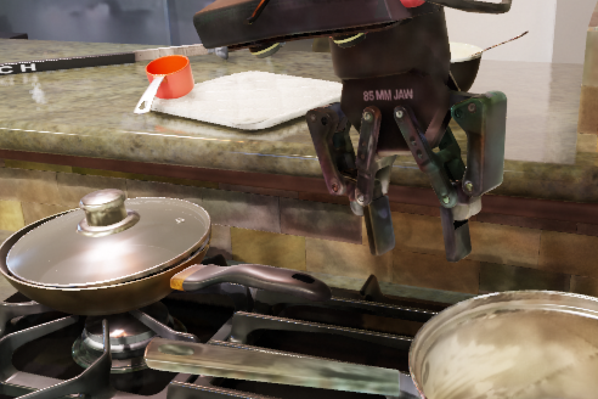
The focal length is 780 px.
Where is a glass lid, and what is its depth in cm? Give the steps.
Position in the image: (134, 243)
Edges: (8, 254), (211, 220)
Apparent size = √((211 - 8)² + (254 - 220)²) = 206 px
Physical size ≈ 19.2 cm
Depth = focal length · physical size / apparent size = 780 · 19.2 / 206 = 72.7 cm
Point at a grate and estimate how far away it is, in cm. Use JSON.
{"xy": [6, 337], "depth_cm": 68.2}
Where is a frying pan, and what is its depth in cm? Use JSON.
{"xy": [127, 294], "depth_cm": 68.6}
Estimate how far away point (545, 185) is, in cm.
73.0
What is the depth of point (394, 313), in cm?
72.5
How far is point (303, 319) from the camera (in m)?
0.812
